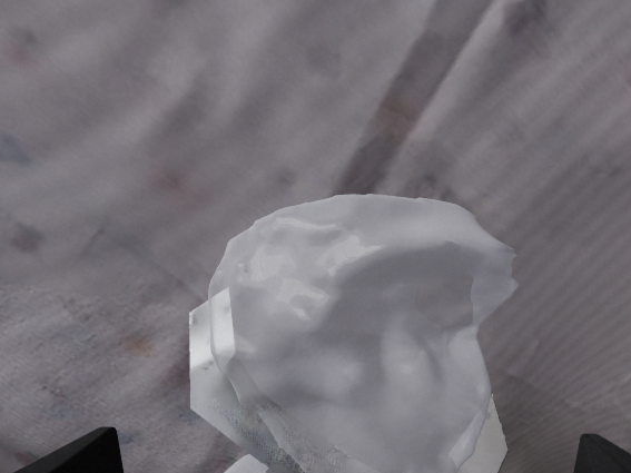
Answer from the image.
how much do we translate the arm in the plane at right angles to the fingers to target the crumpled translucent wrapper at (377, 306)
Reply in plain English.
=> The offset is 0.6 centimeters to the right and 2.2 centimeters up.
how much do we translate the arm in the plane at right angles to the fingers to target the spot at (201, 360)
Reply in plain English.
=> The offset is 3.2 centimeters to the left and 1.2 centimeters up.
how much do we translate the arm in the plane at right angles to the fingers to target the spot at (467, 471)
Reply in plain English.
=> The offset is 2.7 centimeters to the right and 2.2 centimeters down.
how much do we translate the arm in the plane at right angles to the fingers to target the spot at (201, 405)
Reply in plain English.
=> The offset is 3.1 centimeters to the left and 0.5 centimeters up.
